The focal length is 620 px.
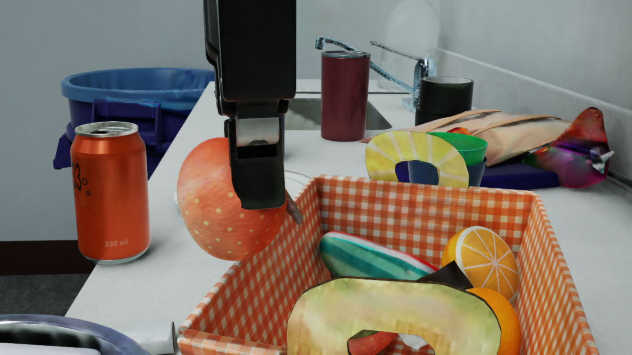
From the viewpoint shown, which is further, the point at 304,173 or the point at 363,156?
the point at 363,156

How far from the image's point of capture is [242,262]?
1.091 feet

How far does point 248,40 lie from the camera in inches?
8.47

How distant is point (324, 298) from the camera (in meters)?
0.244

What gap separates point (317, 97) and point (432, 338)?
1.264m

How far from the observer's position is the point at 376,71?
1275 mm

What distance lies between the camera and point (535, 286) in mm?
390

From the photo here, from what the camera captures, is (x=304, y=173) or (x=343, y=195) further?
(x=304, y=173)

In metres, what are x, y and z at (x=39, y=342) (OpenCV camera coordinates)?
(-0.066, 0.039, 0.147)

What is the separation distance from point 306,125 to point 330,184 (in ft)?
3.276

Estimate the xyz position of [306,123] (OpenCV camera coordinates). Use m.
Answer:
(-0.022, -0.130, 1.484)

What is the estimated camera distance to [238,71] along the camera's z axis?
0.219m

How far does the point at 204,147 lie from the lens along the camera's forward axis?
26.2 cm

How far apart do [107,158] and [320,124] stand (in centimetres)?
98.5

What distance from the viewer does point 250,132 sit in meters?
0.238

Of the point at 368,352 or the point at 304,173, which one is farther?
the point at 304,173

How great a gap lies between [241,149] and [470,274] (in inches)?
8.97
